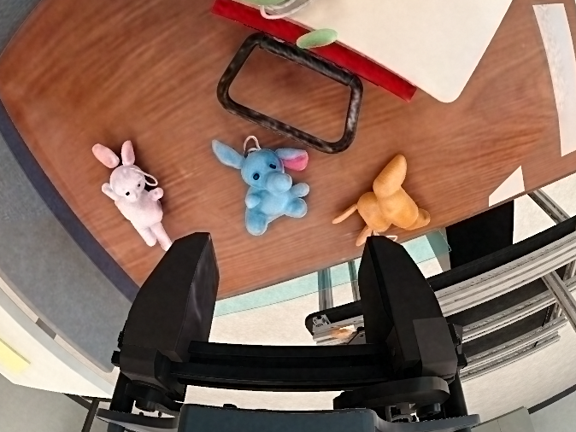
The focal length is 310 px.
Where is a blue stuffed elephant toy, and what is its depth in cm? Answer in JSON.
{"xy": [273, 188], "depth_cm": 22.3}
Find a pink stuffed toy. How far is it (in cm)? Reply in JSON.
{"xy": [140, 204], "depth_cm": 25.6}
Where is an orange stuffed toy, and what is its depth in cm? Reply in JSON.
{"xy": [387, 208], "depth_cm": 25.3}
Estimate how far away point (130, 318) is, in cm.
7.0
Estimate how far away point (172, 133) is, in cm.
24.5
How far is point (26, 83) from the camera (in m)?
0.205
